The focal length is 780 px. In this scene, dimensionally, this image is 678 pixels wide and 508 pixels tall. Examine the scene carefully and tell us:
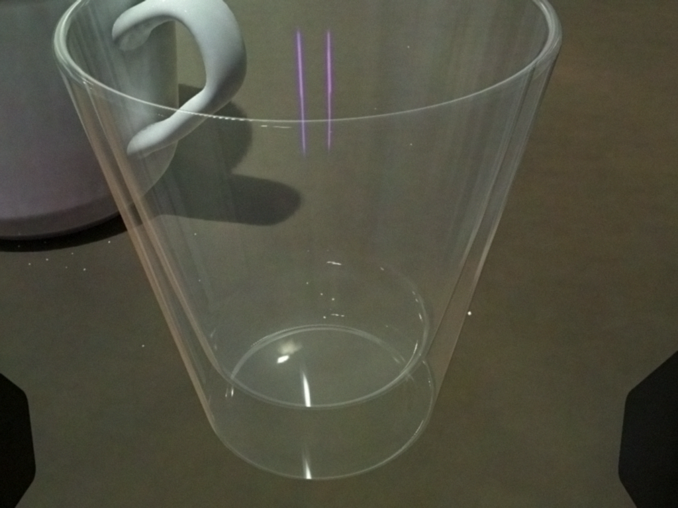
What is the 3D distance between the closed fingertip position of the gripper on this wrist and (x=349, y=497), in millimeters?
57

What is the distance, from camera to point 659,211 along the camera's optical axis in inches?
8.87

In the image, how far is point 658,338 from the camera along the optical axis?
0.601 ft

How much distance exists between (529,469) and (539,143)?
5.28 inches

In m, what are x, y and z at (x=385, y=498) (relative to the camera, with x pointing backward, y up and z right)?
(-0.149, -0.046, 0.009)

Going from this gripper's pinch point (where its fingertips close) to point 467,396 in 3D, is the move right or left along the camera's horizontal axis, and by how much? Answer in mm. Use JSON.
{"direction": "right", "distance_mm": 29}

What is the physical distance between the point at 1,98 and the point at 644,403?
0.152m

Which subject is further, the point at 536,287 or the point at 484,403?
the point at 536,287

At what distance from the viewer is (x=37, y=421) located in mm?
164

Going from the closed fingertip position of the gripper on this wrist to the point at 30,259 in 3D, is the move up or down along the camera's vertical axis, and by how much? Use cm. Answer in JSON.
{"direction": "up", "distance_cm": 2.0}

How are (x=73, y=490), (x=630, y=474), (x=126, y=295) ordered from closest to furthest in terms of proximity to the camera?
(x=630, y=474), (x=73, y=490), (x=126, y=295)

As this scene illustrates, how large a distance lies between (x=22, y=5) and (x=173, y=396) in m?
0.090

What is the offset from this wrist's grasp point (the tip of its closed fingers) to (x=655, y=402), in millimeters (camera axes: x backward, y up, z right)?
(10, 6, 37)

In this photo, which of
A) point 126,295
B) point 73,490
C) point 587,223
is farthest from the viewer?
point 587,223

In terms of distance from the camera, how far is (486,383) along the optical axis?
0.172 metres

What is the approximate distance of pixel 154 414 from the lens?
0.166 m

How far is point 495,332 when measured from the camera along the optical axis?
0.608 feet

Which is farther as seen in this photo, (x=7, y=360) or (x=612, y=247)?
(x=612, y=247)

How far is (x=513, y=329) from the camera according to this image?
0.610 ft

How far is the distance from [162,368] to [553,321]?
0.304 ft

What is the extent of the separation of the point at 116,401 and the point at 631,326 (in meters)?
0.119

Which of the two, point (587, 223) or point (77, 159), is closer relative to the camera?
point (77, 159)

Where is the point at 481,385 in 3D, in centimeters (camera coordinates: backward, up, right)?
(-17.1, -2.9, 3.1)

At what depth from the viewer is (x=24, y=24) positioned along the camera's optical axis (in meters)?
0.170

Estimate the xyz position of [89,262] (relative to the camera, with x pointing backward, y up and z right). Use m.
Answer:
(-0.208, -0.002, -0.066)

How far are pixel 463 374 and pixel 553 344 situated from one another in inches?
0.94

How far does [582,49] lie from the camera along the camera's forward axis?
0.321 meters
